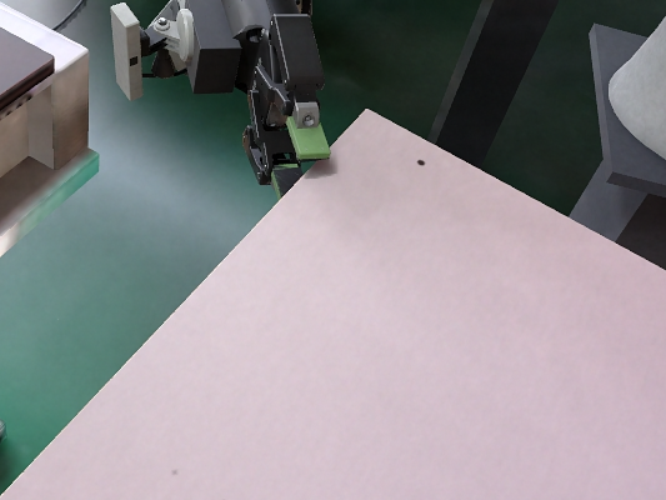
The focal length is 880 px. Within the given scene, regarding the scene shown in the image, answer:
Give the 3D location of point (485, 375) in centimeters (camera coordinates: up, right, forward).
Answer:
(-7.9, 9.6, 55.1)

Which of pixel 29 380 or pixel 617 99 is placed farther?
pixel 29 380

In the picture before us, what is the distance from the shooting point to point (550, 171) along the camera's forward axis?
7.086 ft

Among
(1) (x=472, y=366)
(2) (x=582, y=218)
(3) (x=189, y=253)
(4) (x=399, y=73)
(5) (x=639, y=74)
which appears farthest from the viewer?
(4) (x=399, y=73)

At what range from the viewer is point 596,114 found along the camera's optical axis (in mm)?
2359

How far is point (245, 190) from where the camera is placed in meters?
1.90

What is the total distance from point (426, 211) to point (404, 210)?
0.056 ft

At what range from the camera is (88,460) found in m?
0.46

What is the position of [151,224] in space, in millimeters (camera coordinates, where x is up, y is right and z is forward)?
(52, -366, 1783)

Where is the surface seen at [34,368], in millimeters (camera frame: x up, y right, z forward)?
(-203, -514, 1521)

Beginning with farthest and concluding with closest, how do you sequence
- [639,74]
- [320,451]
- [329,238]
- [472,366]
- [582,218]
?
[582,218], [639,74], [329,238], [472,366], [320,451]

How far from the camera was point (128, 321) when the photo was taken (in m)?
1.62

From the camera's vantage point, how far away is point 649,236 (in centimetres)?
78.9

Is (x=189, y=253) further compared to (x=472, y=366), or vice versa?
(x=189, y=253)

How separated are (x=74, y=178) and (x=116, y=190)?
3.175 feet

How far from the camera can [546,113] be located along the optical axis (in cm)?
231.4

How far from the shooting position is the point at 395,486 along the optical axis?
0.49 m

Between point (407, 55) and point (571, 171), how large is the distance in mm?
538

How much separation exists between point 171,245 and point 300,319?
124.7 cm

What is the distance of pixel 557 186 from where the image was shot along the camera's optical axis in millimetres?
2129

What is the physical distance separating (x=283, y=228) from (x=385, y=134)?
0.446ft

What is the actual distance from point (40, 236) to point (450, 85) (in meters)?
0.93

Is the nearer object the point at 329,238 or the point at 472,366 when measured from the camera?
the point at 472,366
